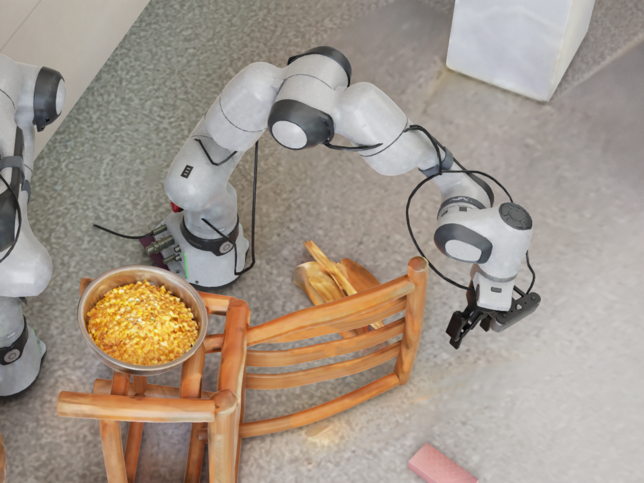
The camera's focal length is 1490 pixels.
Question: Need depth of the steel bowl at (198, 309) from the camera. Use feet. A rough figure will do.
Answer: 9 ft.

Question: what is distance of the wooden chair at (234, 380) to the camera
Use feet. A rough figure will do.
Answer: 9 ft.

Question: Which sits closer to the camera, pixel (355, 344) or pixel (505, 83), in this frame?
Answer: Pixel (355, 344).

